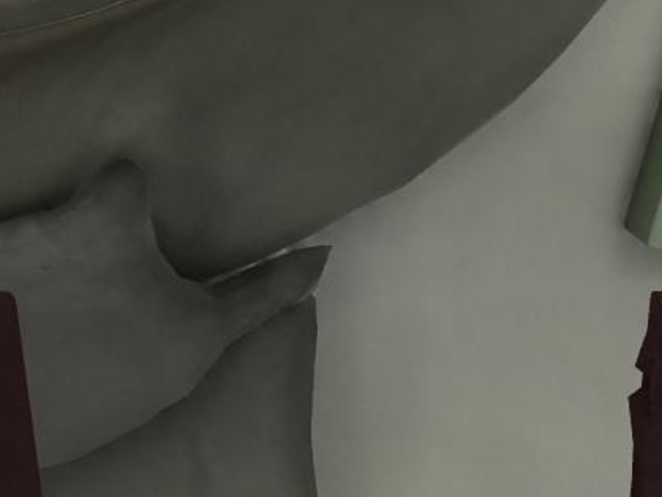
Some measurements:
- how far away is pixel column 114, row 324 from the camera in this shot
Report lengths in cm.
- 13 cm
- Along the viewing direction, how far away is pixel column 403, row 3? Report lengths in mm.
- 128 mm
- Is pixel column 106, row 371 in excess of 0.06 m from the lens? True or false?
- true
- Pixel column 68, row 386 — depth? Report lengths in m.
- 0.13 m
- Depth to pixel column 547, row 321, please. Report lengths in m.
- 0.21 m
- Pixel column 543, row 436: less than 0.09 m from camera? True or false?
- false
